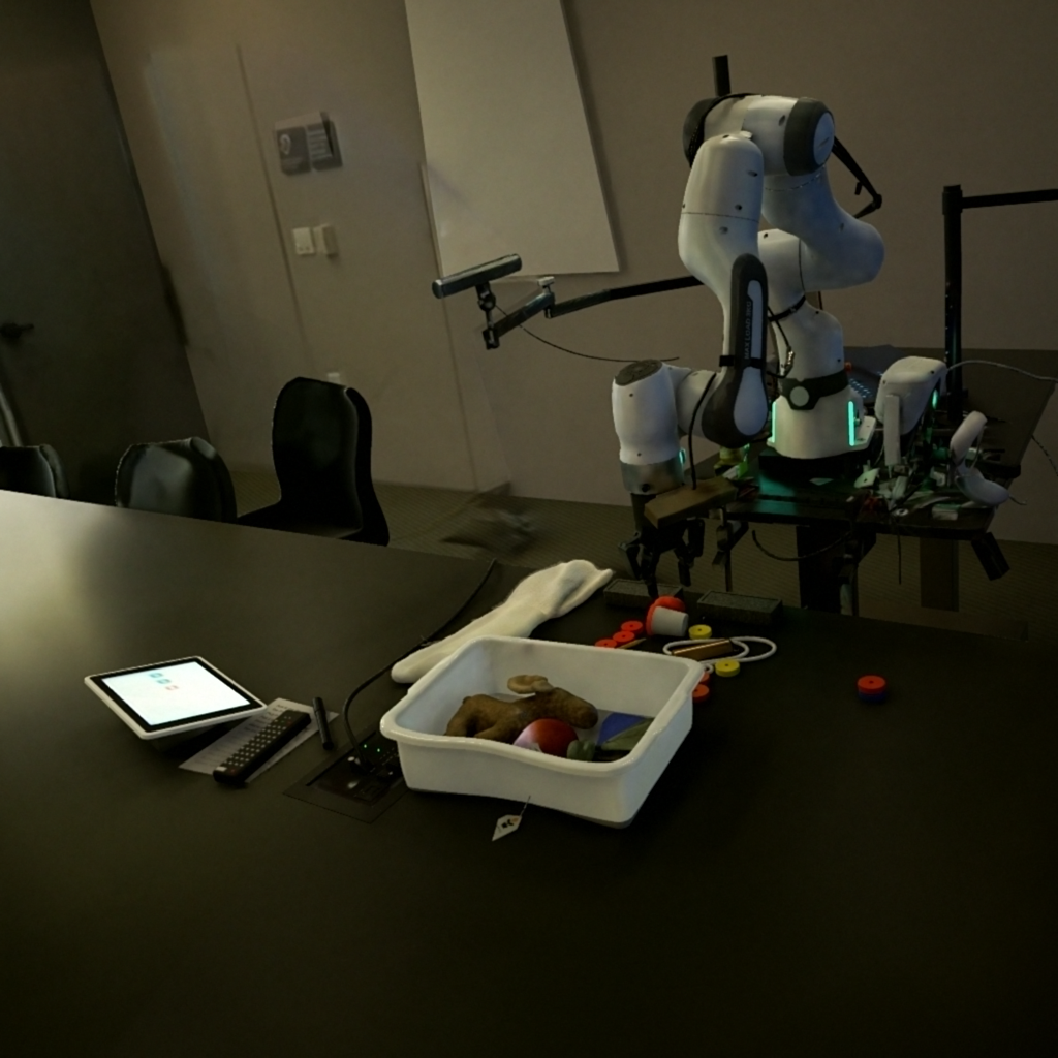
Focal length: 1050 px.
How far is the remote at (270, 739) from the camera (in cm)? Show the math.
Physical size: about 16.5 cm
Opposite edges: (221, 782), (305, 711)
Size in pixels = sqrt((305 - 221)^2 + (782 - 711)^2) = 110 px
Distance = focal length * physical size / size in pixels = 1050 * 16.5 / 110 = 157.5 cm
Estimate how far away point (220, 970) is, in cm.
111.0
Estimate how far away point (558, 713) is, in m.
1.403
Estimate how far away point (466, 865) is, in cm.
120.8
